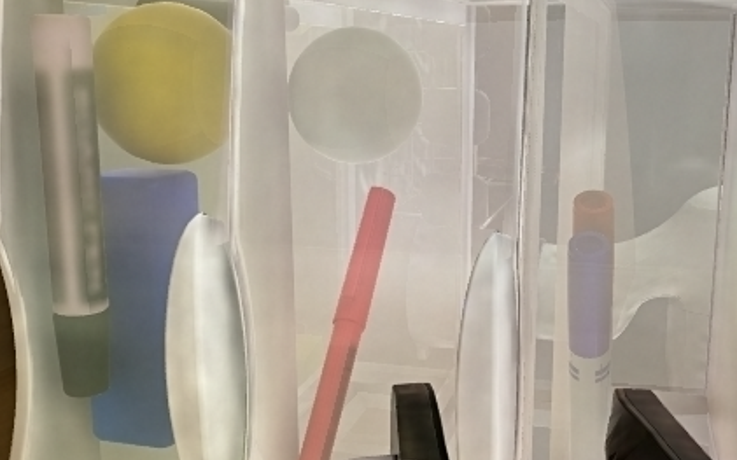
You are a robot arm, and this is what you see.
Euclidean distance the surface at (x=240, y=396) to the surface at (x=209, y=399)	16 mm.
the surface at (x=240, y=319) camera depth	253 mm.
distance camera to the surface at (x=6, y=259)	269 mm.
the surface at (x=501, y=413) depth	218 mm.
